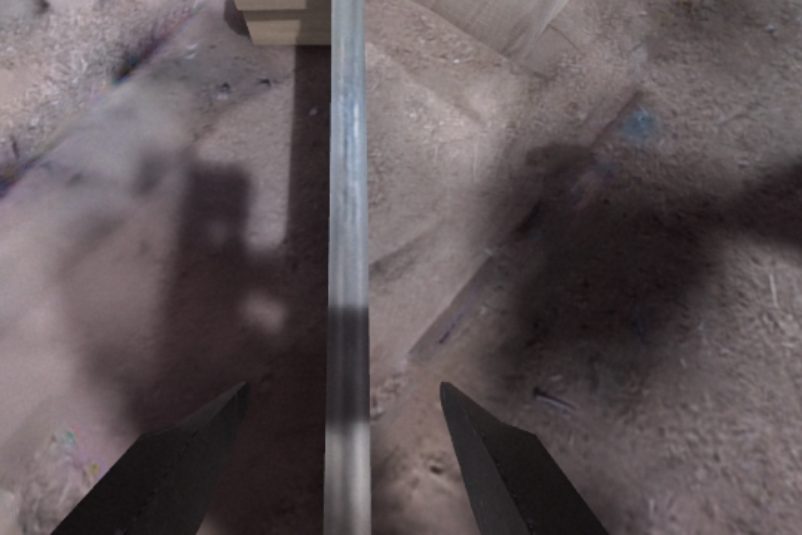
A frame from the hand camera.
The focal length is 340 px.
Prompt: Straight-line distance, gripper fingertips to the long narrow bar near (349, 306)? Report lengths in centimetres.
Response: 3.2

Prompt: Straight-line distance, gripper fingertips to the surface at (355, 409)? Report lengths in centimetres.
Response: 1.8

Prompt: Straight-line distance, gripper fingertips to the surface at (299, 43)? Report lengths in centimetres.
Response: 31.3

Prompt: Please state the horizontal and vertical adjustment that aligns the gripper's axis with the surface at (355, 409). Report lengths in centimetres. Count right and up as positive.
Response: (0.3, -1.5)

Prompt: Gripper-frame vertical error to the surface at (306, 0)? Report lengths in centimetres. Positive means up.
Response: 20.5

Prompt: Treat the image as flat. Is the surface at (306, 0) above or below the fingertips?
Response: above

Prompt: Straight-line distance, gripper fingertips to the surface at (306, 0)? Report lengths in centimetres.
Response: 28.4

